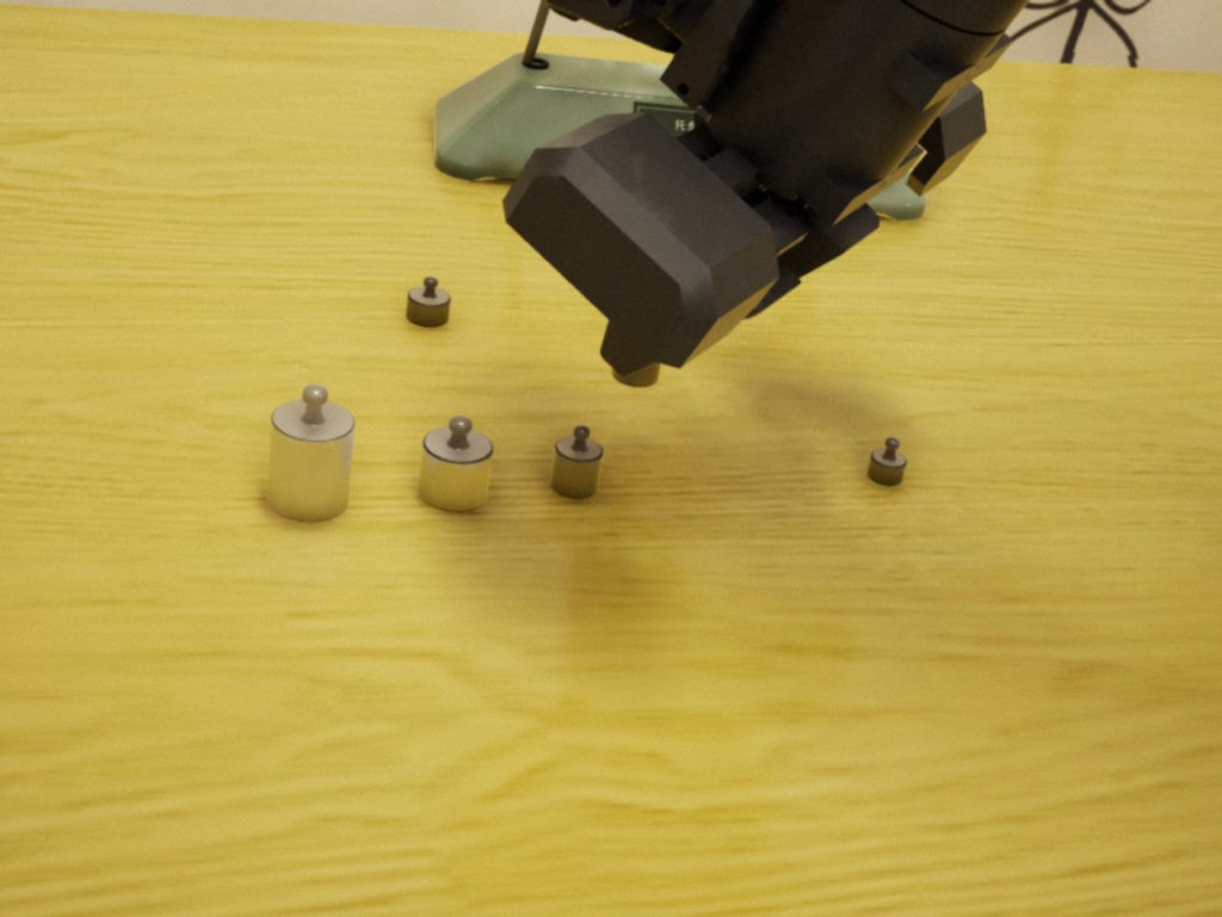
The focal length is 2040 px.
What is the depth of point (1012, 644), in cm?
56.9
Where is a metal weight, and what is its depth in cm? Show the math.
Pixel: (420, 303)
Opposite edges: (428, 277), (428, 326)
Size in the image = 326 − 277 = 49 px
Physical size ≈ 1.7 cm
Depth = focal length × physical size ÷ size in the image = 2040 × 1.7 ÷ 49 = 70.8 cm
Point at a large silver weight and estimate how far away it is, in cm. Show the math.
Pixel: (304, 459)
Opposite edges: (306, 521), (315, 384)
Size in the image = √((315 − 306)² + (521 − 384)²) = 137 px
Physical size ≈ 3.9 cm
Depth = focal length × physical size ÷ size in the image = 2040 × 3.9 ÷ 137 = 58.1 cm
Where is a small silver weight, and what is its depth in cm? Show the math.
Pixel: (890, 472)
Opposite edges: (882, 484), (893, 437)
Size in the image = √((893 − 882)² + (484 − 437)²) = 48 px
Physical size ≈ 1.5 cm
Depth = focal length × physical size ÷ size in the image = 2040 × 1.5 ÷ 48 = 63.8 cm
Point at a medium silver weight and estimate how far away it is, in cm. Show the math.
Pixel: (462, 484)
Opposite edges: (451, 512), (460, 415)
Size in the image = √((460 − 451)² + (512 − 415)²) = 97 px
Physical size ≈ 2.8 cm
Depth = focal length × physical size ÷ size in the image = 2040 × 2.8 ÷ 97 = 58.9 cm
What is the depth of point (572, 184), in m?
0.490
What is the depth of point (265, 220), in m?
0.738
